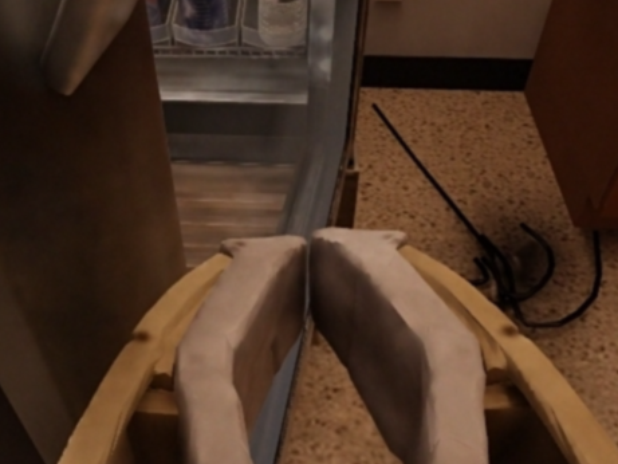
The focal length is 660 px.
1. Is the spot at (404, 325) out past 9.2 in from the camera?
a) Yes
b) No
b) No
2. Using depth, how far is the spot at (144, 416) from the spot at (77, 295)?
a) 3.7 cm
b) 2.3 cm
b) 2.3 cm
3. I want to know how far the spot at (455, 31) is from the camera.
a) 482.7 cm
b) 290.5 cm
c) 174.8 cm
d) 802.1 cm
c) 174.8 cm
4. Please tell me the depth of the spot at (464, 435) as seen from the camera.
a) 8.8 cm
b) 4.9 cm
a) 8.8 cm
